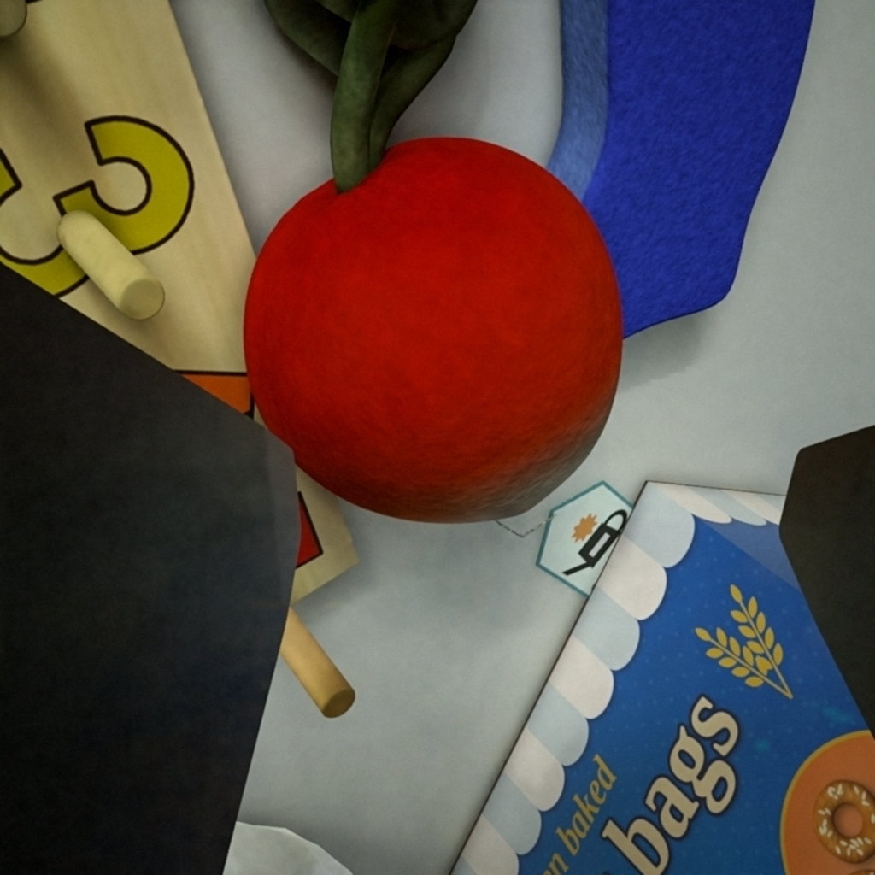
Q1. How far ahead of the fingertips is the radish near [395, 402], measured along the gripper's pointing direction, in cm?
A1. Around 5.7 centimetres

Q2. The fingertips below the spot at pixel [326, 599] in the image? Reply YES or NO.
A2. NO

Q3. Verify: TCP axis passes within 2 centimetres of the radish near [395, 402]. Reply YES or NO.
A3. NO

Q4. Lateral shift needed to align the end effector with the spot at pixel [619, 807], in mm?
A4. Right: 47 millimetres

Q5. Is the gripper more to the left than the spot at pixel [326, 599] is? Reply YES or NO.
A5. NO

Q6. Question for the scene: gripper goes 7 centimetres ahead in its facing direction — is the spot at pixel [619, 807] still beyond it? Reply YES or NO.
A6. YES

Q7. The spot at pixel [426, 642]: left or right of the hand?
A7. Left

